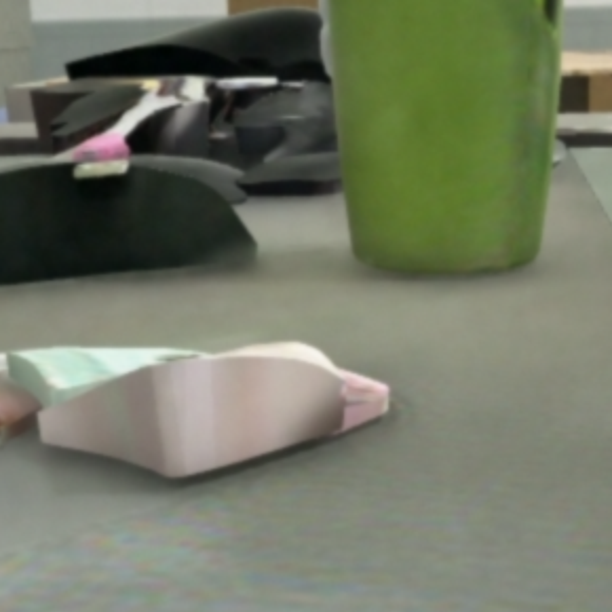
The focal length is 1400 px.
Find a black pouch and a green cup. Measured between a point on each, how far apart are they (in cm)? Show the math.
Black pouch: at (28, 222), depth ≈ 40.1 cm
Green cup: at (402, 30), depth ≈ 37.9 cm
Difference across the image ≈ 11.7 cm
Depth difference = 40.1 − 37.9 = 2.2 cm
Straight-line distance = √(difference across the image² + depth difference²) = √(11.7² + 2.2²) = 11.9 cm
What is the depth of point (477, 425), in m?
0.260
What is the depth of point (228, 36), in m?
0.704
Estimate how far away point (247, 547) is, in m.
0.204
